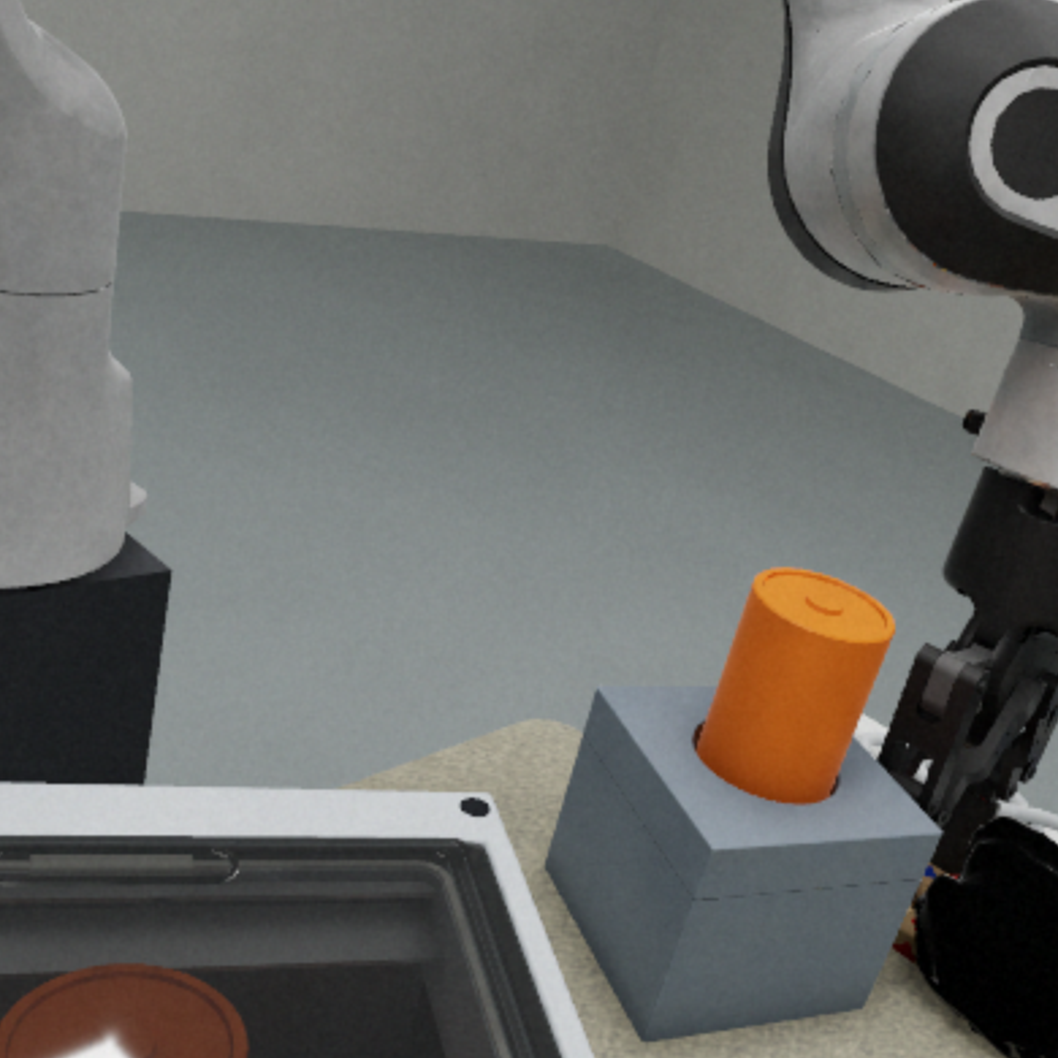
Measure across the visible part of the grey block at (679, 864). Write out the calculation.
Actual size ≈ 12.8 cm
Edges: (556, 821), (895, 940)
Apparent size = √((895 - 556)² + (940 - 821)²) = 359 px
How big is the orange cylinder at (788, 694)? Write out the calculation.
Actual size ≈ 7.9 cm
Edges: (749, 794), (835, 577)
Apparent size = √((835 - 749)² + (794 - 577)²) = 233 px
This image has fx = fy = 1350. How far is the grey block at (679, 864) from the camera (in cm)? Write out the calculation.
Distance from the camera = focal length × actual size / apparent size = 1350 × 12.8 / 359 = 48.1 cm
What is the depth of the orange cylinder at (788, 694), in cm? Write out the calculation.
Distance from the camera = focal length × actual size / apparent size = 1350 × 7.9 / 233 = 45.8 cm
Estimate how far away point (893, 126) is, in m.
0.422
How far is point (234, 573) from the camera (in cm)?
221.1
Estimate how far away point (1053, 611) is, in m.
0.483
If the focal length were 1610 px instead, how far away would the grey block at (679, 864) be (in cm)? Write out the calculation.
Distance from the camera = focal length × actual size / apparent size = 1610 × 12.8 / 359 = 57.4 cm
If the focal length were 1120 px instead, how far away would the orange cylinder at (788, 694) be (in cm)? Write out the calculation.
Distance from the camera = focal length × actual size / apparent size = 1120 × 7.9 / 233 = 38.0 cm
